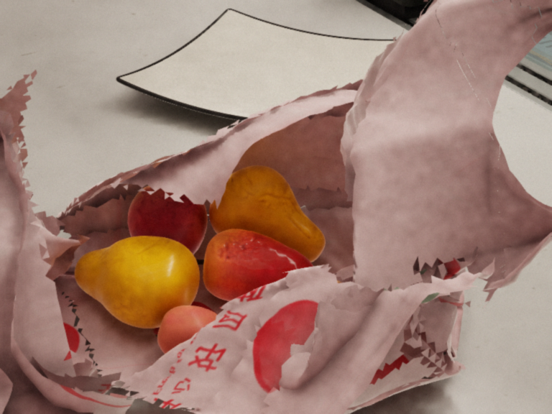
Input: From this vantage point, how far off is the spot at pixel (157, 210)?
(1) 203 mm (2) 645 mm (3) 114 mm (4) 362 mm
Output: (2) 645 mm
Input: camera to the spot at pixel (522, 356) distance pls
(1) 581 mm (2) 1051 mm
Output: (1) 581 mm
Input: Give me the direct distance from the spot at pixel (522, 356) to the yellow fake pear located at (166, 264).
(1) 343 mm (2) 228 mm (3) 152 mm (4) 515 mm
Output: (2) 228 mm
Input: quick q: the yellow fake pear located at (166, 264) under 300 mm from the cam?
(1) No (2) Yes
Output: (1) No
